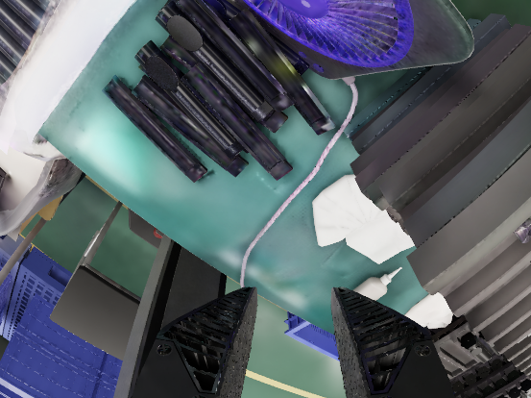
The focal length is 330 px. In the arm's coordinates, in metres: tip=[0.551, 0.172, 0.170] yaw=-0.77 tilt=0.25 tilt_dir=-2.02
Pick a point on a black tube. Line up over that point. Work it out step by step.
Black tube: pixel (169, 76)
Going straight down, the gripper lands at: (278, 135)
Error right in the picture ~ -0.092 m
Error up in the picture ~ 0.066 m
Picture right, in the arm's axes = (cos(yaw), sin(yaw)) = (cos(-0.77), sin(-0.77)) = (0.718, -0.696)
Picture up, in the arm's axes = (-sin(yaw), cos(yaw)) = (0.696, 0.718)
Move = error right * picture right + error up * picture up = -0.092 * (0.718, -0.696) + 0.066 * (0.696, 0.718) = (-0.020, 0.111) m
Goal = tip + move = (0.551, 0.172) + (-0.020, 0.111) = (0.531, 0.283) m
Distance to move = sqrt((-0.020)**2 + 0.111**2) = 0.113 m
Lined up before moving (within 0.02 m)? 0.113 >= 0.02, so no
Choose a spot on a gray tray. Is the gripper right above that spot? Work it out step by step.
Gray tray: pixel (434, 117)
Going straight down, the gripper lands at: (278, 135)
Error right in the picture ~ 0.101 m
Error up in the picture ~ 0.051 m
Picture right, in the arm's axes = (cos(yaw), sin(yaw)) = (cos(-0.77), sin(-0.77)) = (0.718, -0.696)
Picture up, in the arm's axes = (-sin(yaw), cos(yaw)) = (0.696, 0.718)
Move = error right * picture right + error up * picture up = 0.101 * (0.718, -0.696) + 0.051 * (0.696, 0.718) = (0.108, -0.034) m
Goal = tip + move = (0.551, 0.172) + (0.108, -0.034) = (0.659, 0.138) m
Distance to move = sqrt(0.108**2 + (-0.034)**2) = 0.113 m
Lined up (within 0.02 m)? 0.113 >= 0.02, so no
